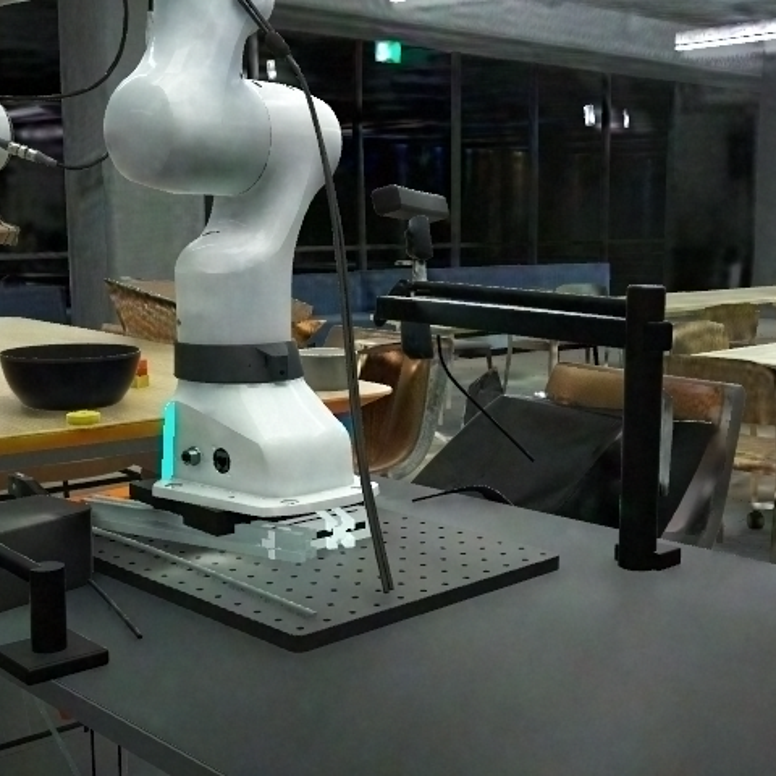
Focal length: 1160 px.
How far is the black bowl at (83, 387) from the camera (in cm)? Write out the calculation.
Physical span ≈ 15.2 cm
Edges: (5, 376), (135, 376)
Span in the image = 135 - 5 = 130 px
Depth = focal length × physical span / span in the image = 1160 × 15.2 / 130 = 135.6 cm
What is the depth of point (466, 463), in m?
1.73
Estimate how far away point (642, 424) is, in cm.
101.4
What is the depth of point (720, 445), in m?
1.70
